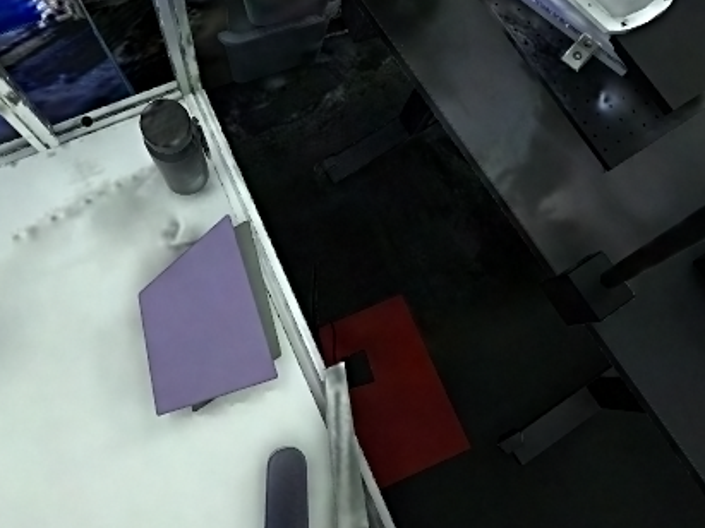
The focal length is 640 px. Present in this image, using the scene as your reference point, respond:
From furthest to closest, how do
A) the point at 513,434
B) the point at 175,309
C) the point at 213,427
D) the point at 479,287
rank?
the point at 479,287 → the point at 513,434 → the point at 213,427 → the point at 175,309

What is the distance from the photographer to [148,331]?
923mm

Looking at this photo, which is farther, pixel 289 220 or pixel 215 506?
pixel 289 220

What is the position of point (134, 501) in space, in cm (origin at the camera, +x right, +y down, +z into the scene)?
(-33.3, 36.2, 95.9)

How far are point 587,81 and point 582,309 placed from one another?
13.88 inches

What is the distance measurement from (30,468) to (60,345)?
0.621 ft

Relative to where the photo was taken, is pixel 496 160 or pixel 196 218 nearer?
pixel 496 160

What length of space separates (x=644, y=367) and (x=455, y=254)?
0.957 meters

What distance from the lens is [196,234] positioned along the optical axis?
1.043 meters

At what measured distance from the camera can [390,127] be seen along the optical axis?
1.838 m

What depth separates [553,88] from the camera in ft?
3.261

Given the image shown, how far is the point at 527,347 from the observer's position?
1.871 m

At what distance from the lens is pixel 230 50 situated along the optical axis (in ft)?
5.450

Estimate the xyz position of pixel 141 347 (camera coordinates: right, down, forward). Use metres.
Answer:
(-0.338, 0.133, 0.999)

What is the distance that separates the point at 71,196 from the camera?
102.3cm

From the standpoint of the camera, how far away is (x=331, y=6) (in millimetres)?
1641

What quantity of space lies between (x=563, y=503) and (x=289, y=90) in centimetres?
139.7

